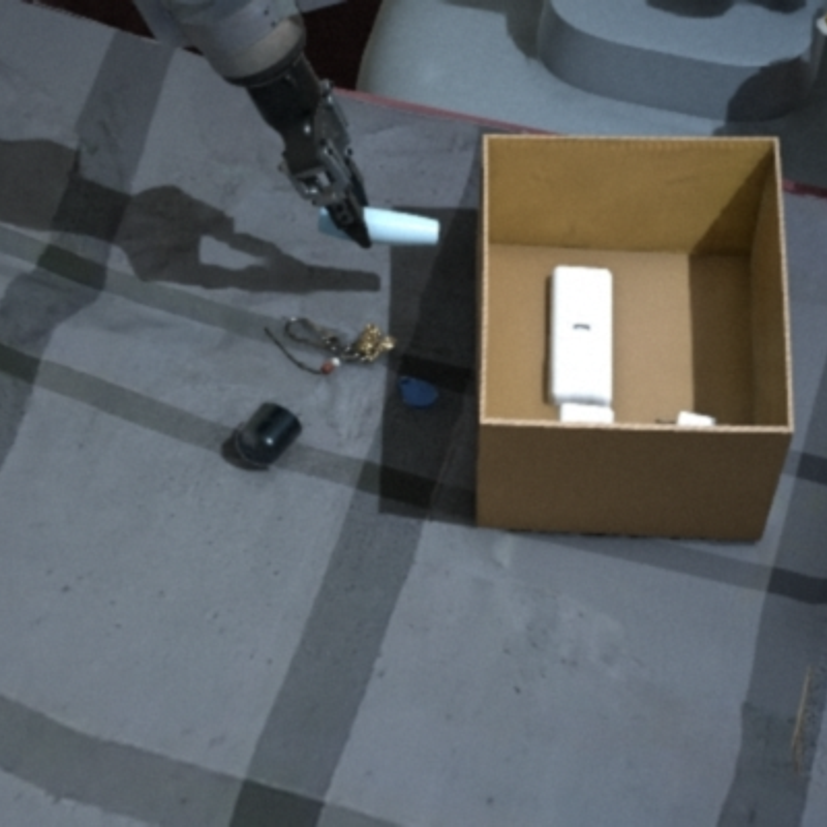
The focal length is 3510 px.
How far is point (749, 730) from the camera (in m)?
2.41
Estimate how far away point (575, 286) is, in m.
2.67
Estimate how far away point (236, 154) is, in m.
2.78
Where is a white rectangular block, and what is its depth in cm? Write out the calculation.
Position in the image: (584, 333)
Endpoints: (550, 337), (611, 337)
Size in pixels = 611 - 550 = 61 px
Actual size ≈ 4.6 cm
Distance from the camera = focal length · actual size / size in pixels = 3510 · 4.6 / 61 = 264.7 cm
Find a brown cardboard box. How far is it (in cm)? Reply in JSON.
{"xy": [706, 261], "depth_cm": 271.1}
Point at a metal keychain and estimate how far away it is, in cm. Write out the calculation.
Position in the image: (366, 342)
Endpoints: (289, 336), (394, 346)
Size in pixels = √((394 - 289)² + (346 - 336)²) = 105 px
Actual size ≈ 8.0 cm
Distance from the camera = focal length · actual size / size in pixels = 3510 · 8.0 / 105 = 267.4 cm
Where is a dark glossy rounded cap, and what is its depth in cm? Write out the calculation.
Position in the image: (267, 441)
Endpoints: (246, 460), (289, 409)
Size in pixels = √((289 - 246)² + (460 - 409)²) = 67 px
Actual size ≈ 4.9 cm
Distance from the camera = focal length · actual size / size in pixels = 3510 · 4.9 / 67 = 256.7 cm
